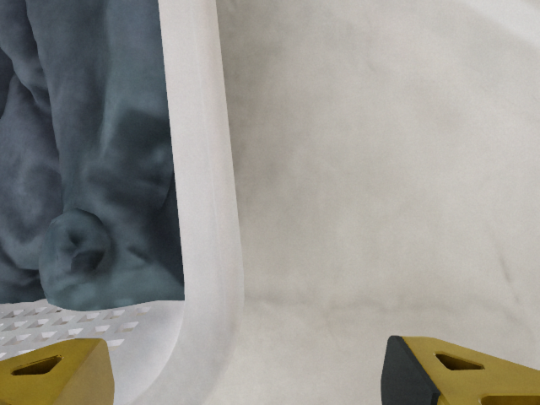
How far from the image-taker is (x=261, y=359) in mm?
225

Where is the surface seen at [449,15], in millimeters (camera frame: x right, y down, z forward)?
(69, -72, 219)

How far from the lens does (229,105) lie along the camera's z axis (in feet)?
0.774

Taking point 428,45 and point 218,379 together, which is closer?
point 218,379

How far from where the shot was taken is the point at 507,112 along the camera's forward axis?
212 mm

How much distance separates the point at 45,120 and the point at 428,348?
169 millimetres

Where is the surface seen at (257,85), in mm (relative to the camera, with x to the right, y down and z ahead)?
(-5, -48, 234)

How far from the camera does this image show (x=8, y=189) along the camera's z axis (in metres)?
0.212

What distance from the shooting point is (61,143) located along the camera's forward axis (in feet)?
0.594

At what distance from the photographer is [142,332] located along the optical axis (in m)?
0.179

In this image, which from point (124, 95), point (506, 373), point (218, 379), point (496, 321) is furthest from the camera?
point (496, 321)

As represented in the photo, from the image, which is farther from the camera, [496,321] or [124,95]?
[496,321]

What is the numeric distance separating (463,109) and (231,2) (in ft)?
0.344

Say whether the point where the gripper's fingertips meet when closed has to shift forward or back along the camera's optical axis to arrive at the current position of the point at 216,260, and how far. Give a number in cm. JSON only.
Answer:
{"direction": "forward", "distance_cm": 2.5}

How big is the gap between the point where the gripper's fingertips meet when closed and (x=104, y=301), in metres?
0.089

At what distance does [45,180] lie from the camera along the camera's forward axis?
0.667 ft

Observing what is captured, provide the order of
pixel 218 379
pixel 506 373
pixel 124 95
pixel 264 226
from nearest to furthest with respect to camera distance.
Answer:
pixel 506 373 < pixel 218 379 < pixel 124 95 < pixel 264 226

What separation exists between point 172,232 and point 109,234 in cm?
1.8

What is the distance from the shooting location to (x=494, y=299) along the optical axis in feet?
0.683

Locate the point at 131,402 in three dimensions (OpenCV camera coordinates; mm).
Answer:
(-31, 44, 125)

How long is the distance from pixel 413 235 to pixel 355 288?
30 millimetres

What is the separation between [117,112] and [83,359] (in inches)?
3.61

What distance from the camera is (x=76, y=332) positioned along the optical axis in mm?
195

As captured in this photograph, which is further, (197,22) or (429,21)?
(429,21)

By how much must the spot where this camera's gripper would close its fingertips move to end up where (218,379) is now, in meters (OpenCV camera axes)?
(-0.007, 0.011, 0.027)

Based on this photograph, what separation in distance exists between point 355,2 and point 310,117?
0.050m

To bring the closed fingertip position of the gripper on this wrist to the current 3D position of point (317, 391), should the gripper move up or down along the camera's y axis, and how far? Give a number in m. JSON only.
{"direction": "down", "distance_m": 0.046}
